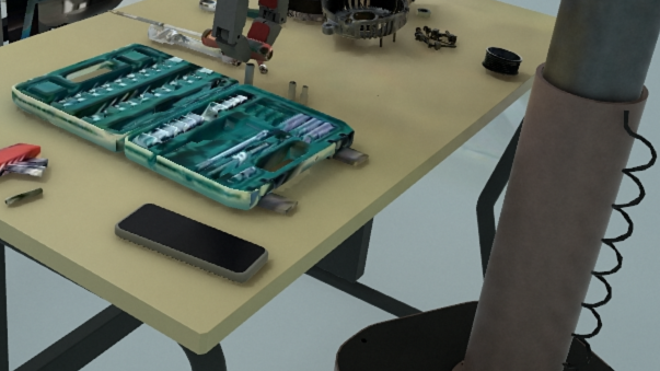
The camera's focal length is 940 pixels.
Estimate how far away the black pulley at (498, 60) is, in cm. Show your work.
Real size ≈ 5.5 cm
Endpoints: (485, 56), (518, 66)
Size in pixels = sqrt((518 - 485)^2 + (66 - 56)^2) = 34 px
Depth = focal length * real size / size in pixels = 940 * 5.5 / 34 = 152.1 cm
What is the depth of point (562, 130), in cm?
131.7
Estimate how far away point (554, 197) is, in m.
1.357
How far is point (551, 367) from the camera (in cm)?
149.8
